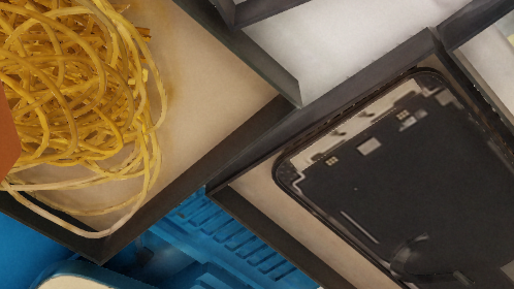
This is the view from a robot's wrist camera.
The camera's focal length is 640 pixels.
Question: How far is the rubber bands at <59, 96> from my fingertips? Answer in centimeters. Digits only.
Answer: 13.8

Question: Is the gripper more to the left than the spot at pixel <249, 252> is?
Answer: no

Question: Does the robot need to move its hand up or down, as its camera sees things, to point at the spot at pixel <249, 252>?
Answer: down

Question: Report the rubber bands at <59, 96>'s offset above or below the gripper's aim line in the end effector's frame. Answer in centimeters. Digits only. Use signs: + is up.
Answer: -5.7

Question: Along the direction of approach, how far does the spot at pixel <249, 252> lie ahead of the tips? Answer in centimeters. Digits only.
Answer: 13.7

